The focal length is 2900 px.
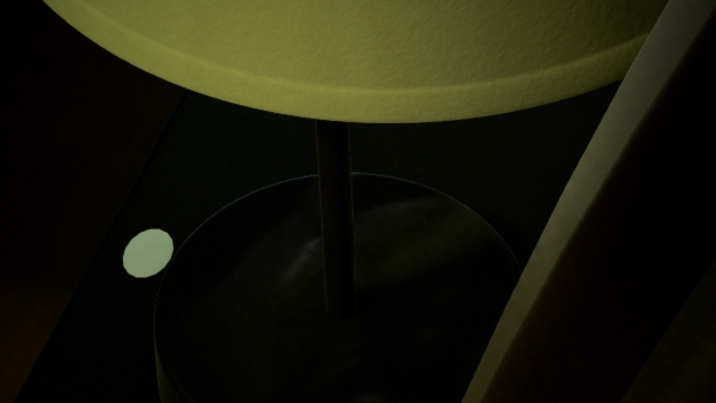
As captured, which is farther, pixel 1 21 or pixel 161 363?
pixel 1 21

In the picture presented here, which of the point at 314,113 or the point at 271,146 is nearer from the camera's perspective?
the point at 314,113

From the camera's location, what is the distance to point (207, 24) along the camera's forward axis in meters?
0.67

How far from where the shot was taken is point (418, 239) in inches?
36.36

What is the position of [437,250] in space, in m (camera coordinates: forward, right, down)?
(0.920, 0.025, 0.015)

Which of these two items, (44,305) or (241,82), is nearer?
(241,82)

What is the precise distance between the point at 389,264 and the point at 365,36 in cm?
26.5

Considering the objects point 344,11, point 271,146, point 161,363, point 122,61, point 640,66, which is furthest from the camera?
point 122,61

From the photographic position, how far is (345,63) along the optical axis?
0.66 meters

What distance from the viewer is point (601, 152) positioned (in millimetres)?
516

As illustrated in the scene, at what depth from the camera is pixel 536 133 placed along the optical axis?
0.99m

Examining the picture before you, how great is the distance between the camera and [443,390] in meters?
0.88

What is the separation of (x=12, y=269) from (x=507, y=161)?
2.931 feet

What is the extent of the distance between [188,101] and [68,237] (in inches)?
33.64

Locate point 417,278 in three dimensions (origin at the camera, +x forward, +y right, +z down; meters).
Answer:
(0.913, 0.019, 0.024)

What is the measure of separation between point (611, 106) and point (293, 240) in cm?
39.5

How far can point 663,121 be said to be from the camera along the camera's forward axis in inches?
18.48

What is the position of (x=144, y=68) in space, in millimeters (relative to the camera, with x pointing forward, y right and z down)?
(687, -50, -31)

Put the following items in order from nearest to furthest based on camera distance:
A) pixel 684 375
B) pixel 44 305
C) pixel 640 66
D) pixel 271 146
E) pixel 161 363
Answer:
pixel 684 375 < pixel 640 66 < pixel 161 363 < pixel 271 146 < pixel 44 305

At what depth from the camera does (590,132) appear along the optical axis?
3.259ft

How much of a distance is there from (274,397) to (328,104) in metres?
0.23

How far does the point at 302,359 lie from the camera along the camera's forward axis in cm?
89.2

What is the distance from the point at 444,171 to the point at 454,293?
85 mm
